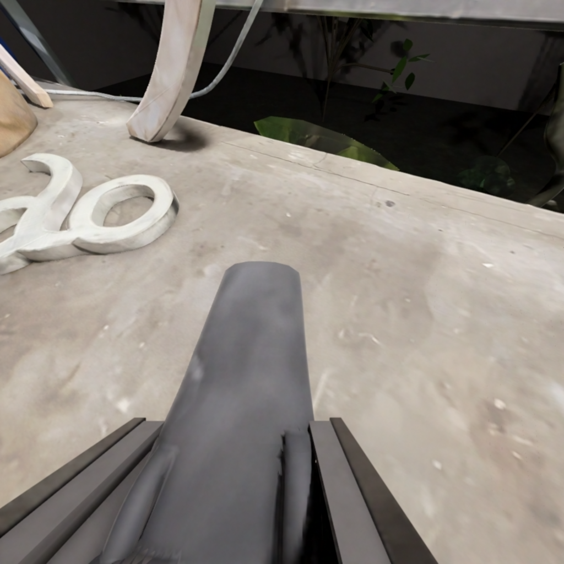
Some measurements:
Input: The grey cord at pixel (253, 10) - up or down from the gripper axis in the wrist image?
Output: Up.
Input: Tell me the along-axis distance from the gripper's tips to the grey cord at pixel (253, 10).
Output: 8.2 cm.
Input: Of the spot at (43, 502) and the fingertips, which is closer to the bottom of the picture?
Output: The spot at (43, 502).
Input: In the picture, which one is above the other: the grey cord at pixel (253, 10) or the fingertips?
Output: The grey cord at pixel (253, 10).
